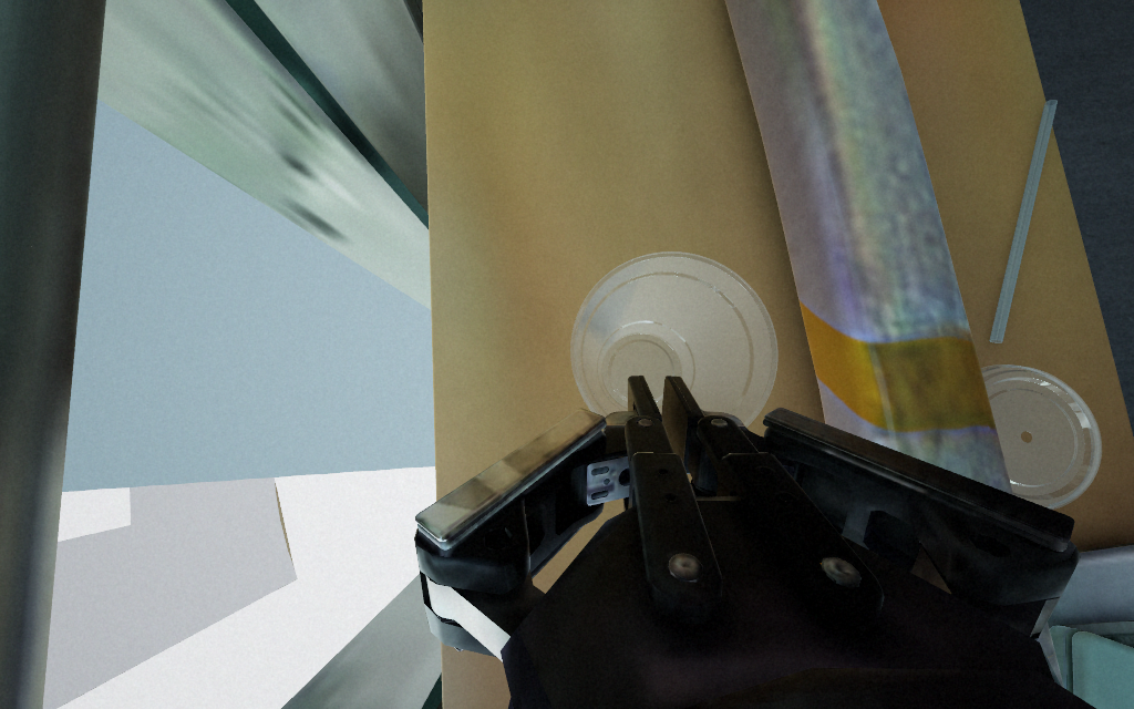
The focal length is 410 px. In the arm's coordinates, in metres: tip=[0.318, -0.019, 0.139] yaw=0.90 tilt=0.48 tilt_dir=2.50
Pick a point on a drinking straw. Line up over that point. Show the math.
Drinking straw: at (1022, 218)
Going straight down, the gripper lands at: (627, 402)
Gap right in the image ≈ 0.274 m
Gap up in the image ≈ 0.128 m
Image right, in the arm's axes = (cos(yaw), sin(yaw)) = (cos(0.90), sin(0.90)) = (0.622, 0.783)
Image up, in the arm's axes = (-sin(yaw), cos(yaw)) = (-0.783, 0.622)
Move = gap right × image right + gap up × image up = 0.274 × (0.622, 0.783) + 0.128 × (-0.783, 0.622) = (0.070, 0.294) m
Target = tip + move = (0.318, -0.019) + (0.070, 0.294) = (0.388, 0.275) m
Distance to move = √(0.070² + 0.294²) = 0.302 m
Lined up to begin with (within 0.02 m)? 0.302 ≥ 0.02, so no
